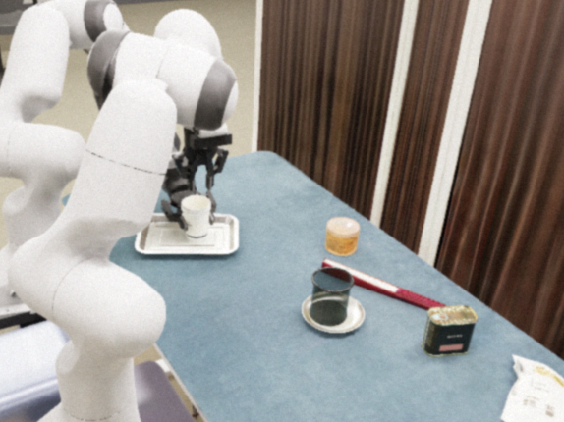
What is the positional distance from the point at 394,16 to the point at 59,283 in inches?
59.42

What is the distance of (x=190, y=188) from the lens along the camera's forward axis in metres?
1.52

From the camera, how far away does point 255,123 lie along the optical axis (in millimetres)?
2413

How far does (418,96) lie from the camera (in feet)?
6.32

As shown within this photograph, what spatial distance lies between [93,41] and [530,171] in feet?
3.63

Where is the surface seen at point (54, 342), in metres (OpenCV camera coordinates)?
(-0.448, 0.260, 1.259)

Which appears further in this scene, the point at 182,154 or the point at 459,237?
the point at 459,237

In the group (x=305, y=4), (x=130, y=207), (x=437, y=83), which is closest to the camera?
(x=130, y=207)

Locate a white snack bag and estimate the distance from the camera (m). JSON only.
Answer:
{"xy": [541, 387], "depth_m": 1.215}

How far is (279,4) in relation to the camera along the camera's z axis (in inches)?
85.42

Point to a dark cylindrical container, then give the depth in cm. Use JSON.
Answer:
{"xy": [329, 306], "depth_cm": 136.2}

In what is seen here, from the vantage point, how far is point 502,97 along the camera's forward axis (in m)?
1.56

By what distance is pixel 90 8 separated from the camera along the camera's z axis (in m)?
1.32

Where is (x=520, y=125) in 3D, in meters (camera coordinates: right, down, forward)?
(0.592, -0.214, 1.593)

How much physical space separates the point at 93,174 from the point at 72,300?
166mm

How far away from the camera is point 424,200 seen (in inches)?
72.02

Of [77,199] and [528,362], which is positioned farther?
[528,362]

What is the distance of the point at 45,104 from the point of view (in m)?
1.27

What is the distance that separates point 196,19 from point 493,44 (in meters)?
0.83
